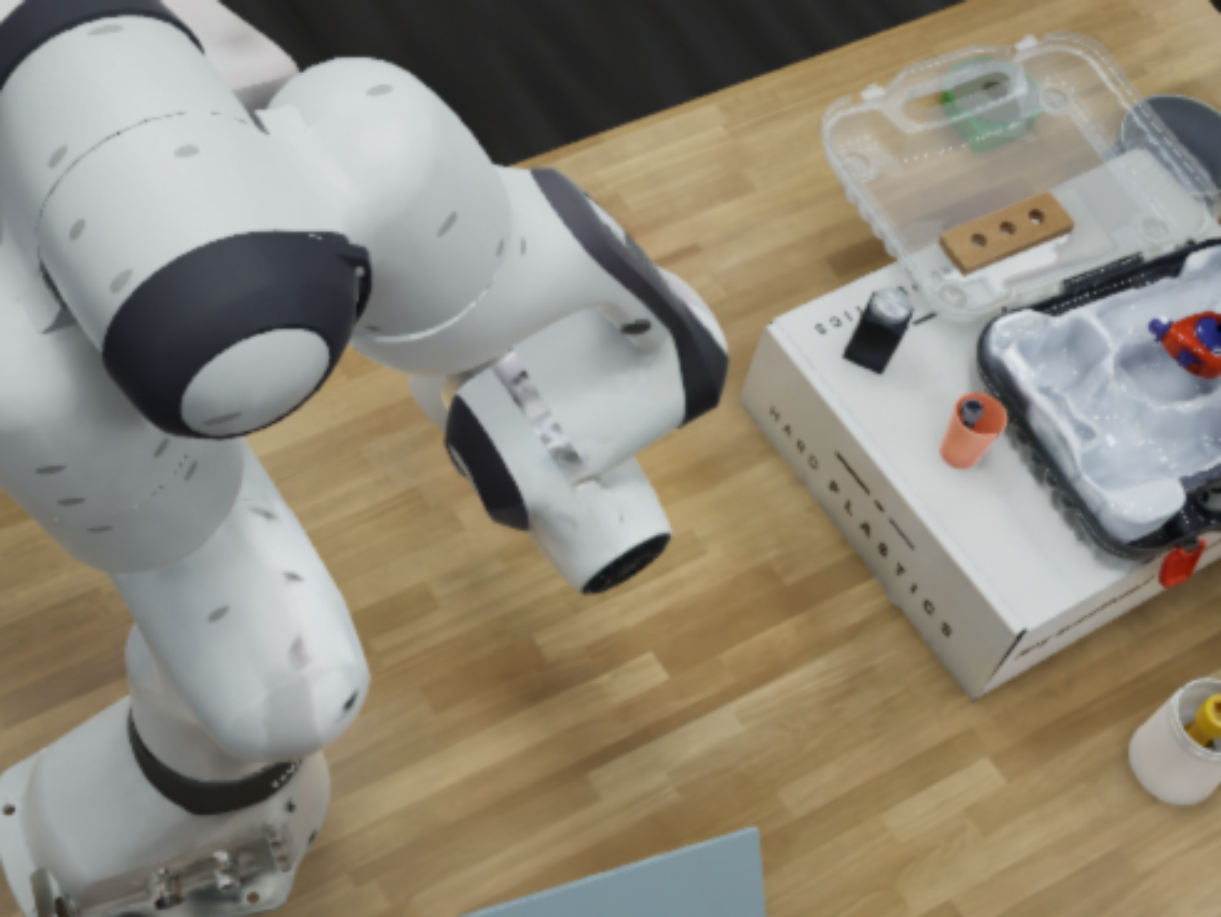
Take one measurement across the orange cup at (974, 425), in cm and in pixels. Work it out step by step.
Physical size ≈ 6.2 cm
Opposite edges: (953, 468), (989, 396)
Size in the image = √((989 - 953)² + (468 - 396)²) = 80 px
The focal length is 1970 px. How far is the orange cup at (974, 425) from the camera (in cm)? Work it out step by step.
Depth = focal length × physical size / size in the image = 1970 × 6.2 / 80 = 152.7 cm
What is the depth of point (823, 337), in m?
1.58
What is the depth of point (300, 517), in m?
1.56
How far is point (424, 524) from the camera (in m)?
1.57
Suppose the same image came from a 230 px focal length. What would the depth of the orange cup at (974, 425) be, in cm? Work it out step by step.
Depth = focal length × physical size / size in the image = 230 × 6.2 / 80 = 17.8 cm
